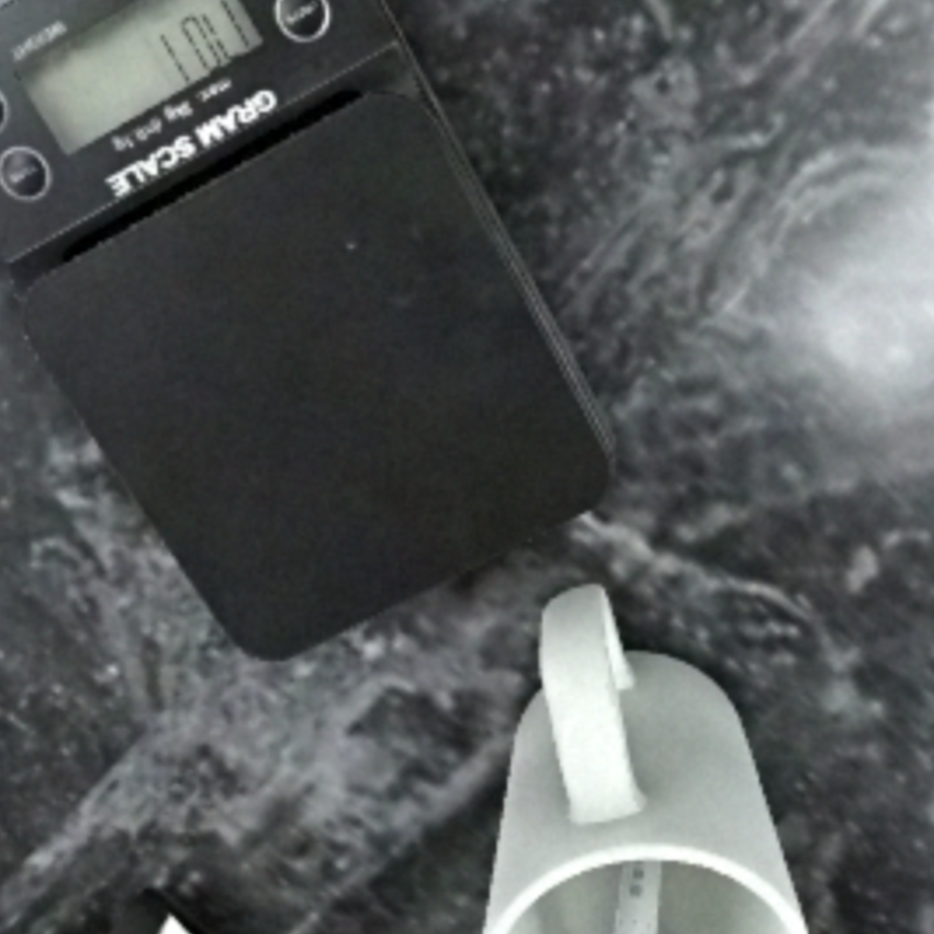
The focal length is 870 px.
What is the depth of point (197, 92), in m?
0.24
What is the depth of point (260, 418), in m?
0.24
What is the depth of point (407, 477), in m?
0.25
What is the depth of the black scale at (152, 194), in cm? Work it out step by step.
True size ~ 13.0 cm
Edge pixels: (53, 379), (468, 158)
Size in the image = sqrt((468 - 53)**2 + (379 - 158)**2) = 470 px
Depth = focal length * true size / size in the image = 870 * 13.0 / 470 = 24.1 cm
